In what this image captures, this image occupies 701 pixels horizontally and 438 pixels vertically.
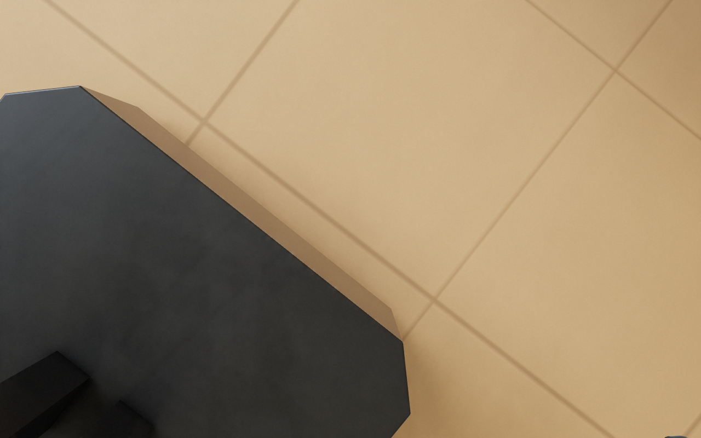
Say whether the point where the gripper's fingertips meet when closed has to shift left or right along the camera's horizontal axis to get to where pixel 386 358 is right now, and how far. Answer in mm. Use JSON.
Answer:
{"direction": "right", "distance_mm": 41}

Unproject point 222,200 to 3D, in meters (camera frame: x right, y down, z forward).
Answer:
(-0.149, -0.021, 0.755)

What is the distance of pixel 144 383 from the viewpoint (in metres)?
0.766

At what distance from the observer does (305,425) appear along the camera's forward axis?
2.523ft

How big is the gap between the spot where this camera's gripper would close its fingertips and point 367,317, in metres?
0.659

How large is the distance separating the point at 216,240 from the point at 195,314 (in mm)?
92

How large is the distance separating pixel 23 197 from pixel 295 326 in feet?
1.151

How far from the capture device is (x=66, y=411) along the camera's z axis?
76.7 cm

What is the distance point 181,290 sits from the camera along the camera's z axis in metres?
0.760

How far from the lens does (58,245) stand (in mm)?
757

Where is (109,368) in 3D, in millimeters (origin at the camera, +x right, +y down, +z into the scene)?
(-285, 177, 765)

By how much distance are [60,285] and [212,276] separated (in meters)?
0.178

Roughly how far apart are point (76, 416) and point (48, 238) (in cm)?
21.3

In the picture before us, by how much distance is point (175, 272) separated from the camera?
759 millimetres

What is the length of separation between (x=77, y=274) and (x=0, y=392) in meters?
0.169

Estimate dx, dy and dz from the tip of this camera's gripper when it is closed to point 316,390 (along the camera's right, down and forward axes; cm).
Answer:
(-4.2, 16.1, 65.9)

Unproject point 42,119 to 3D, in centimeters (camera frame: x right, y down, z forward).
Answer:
(-35.6, -11.6, 74.9)

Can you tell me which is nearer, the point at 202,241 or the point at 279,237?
the point at 202,241

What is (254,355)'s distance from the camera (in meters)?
0.764

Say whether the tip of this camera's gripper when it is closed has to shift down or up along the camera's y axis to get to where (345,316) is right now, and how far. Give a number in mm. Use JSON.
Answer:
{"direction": "down", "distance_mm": 73}

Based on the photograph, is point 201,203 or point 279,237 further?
point 279,237

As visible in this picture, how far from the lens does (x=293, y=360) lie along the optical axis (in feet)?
2.509

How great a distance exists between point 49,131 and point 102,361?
27.5cm

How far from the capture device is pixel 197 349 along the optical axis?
2.506 feet
